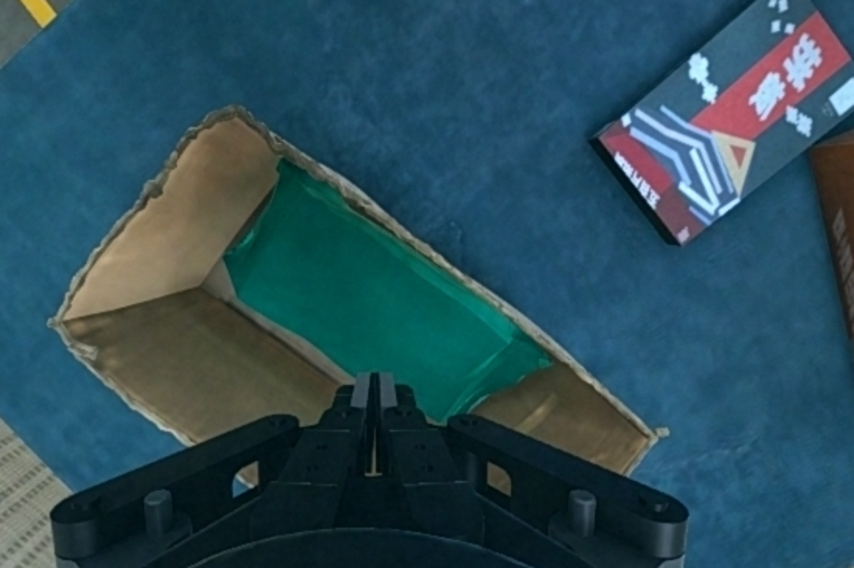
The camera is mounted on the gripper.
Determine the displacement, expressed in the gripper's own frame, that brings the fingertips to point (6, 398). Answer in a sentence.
It's 0.296m left, 0.071m down and 0.185m forward.

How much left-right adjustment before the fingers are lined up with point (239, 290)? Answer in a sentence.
My estimate is 0.091m left.

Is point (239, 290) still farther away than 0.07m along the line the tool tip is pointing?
Yep

